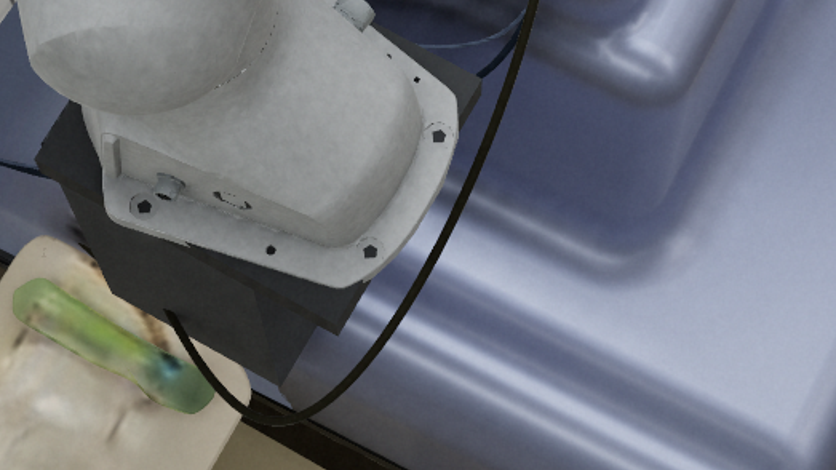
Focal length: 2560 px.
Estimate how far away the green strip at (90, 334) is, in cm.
192.3
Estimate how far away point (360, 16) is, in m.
1.457
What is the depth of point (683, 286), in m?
1.849
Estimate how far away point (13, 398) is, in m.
1.870
